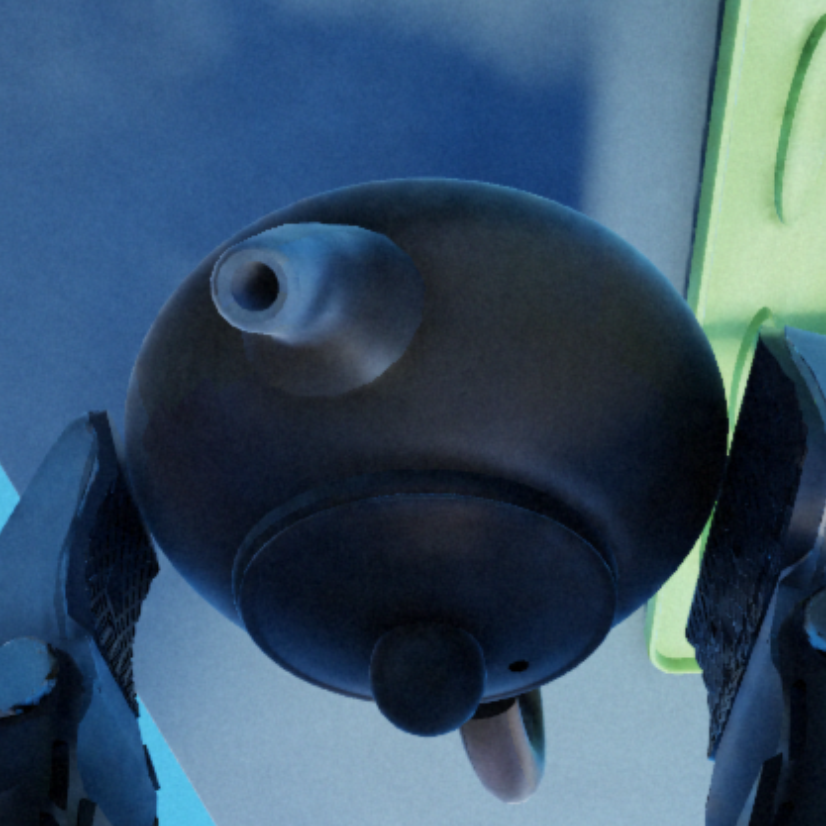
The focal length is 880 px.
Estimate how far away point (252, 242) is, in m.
0.07
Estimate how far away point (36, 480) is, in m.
0.11
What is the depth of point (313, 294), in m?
0.08
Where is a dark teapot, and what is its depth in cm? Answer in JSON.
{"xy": [529, 355], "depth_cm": 9.3}
